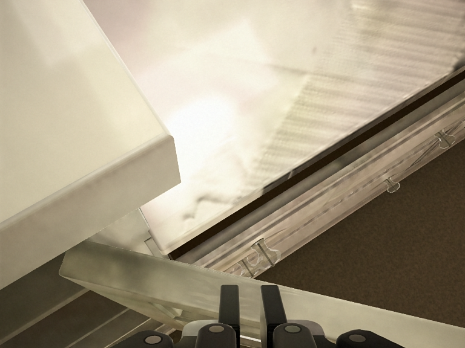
the spot at (313, 19) left-right relation to gripper	right
fingertip plane to the spot at (175, 5) (mm)	322
gripper-frame in-plane end effector move to the spot at (175, 5) (mm)	65 to the left, 186 up
the spot at (343, 33) left or right of hand	right
EE-frame vertical error the spot at (343, 33) (mm)	157 up
Vertical gripper aim correction toward the spot at (313, 19) (wrist cam)	up
the spot at (343, 33) forward distance from tips along the tool axis (mm)	313
